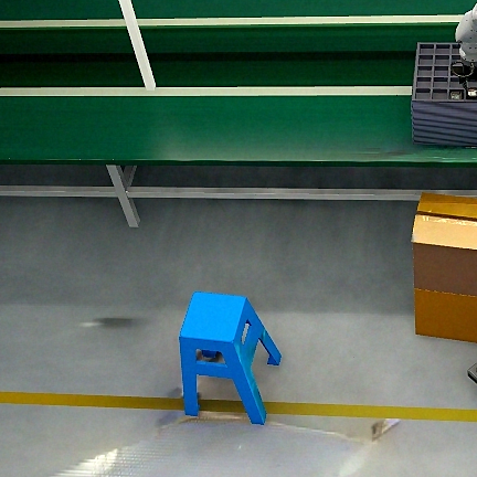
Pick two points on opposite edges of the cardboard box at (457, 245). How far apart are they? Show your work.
Actual size ≈ 35.6 cm
Endpoints: (452, 293), (463, 196)
Apparent size = √((463 - 452)² + (293 - 196)²) = 98 px
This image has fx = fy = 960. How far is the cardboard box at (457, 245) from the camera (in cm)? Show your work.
Depth = focal length × actual size / apparent size = 960 × 35.6 / 98 = 348.7 cm
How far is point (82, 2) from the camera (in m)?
3.980
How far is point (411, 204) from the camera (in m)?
4.120
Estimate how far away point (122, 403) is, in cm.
360.9
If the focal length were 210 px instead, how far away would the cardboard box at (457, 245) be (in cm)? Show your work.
Depth = focal length × actual size / apparent size = 210 × 35.6 / 98 = 76.3 cm
